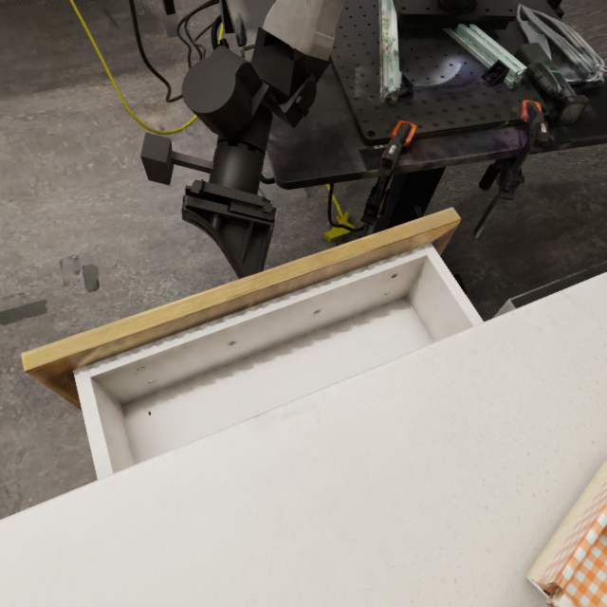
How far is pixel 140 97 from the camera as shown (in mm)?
1758

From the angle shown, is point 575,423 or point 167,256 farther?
point 167,256

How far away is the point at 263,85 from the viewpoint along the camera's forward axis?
18.51 inches

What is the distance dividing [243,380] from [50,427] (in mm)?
903

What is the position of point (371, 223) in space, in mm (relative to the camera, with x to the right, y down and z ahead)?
(106, -125, 707)

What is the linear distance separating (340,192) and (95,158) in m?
0.875

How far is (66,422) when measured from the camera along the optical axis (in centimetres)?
118.0

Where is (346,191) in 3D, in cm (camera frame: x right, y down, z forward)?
(15.2, -39.5, 159.5)

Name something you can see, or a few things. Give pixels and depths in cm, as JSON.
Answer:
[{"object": "grey cable", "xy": [589, 64], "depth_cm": 75.2}]

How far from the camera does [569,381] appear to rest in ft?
1.224

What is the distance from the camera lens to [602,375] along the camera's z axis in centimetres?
37.7

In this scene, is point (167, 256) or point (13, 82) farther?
point (13, 82)

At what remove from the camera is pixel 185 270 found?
55.51 inches

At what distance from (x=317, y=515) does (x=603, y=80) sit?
824 mm

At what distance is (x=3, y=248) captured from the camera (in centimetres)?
141.0

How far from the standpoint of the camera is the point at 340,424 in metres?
0.346

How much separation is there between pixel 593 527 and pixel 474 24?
0.791 metres

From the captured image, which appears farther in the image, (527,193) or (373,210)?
(527,193)
